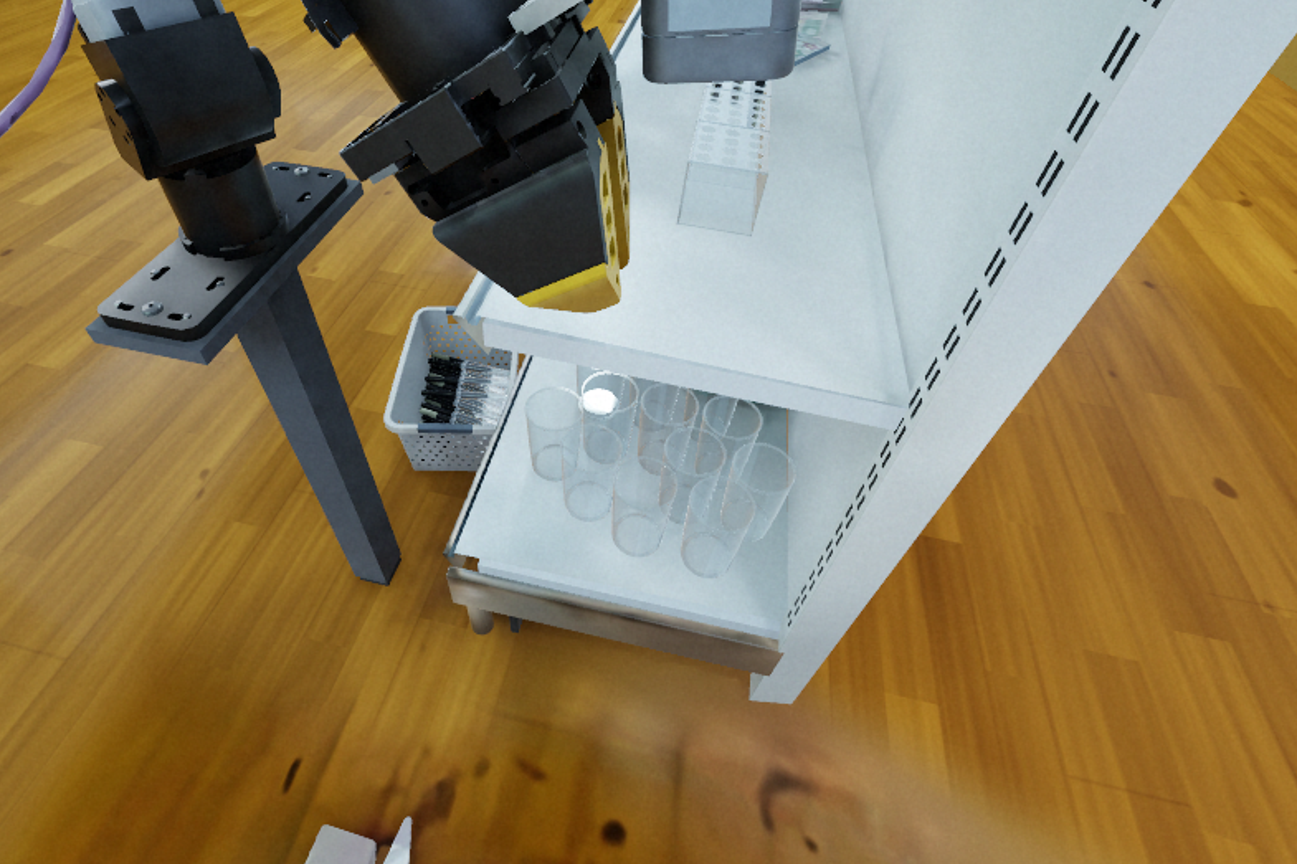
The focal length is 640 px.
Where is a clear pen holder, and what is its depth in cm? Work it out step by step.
Pixel: (719, 184)
Edge pixels: (690, 147), (768, 160)
Span in the image = √((768 - 690)² + (160 - 147)²) = 79 px
True span ≈ 6.1 cm
Depth = focal length × true span / span in the image = 640 × 6.1 / 79 = 49.4 cm
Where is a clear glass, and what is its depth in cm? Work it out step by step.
Pixel: (653, 494)
Edge pixels: (642, 556), (647, 456)
Span in the image = √((647 - 642)² + (556 - 456)²) = 100 px
True span ≈ 10.8 cm
Depth = focal length × true span / span in the image = 640 × 10.8 / 100 = 69.1 cm
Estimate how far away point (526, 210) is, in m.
0.203
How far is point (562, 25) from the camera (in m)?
0.200
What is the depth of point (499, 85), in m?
0.171
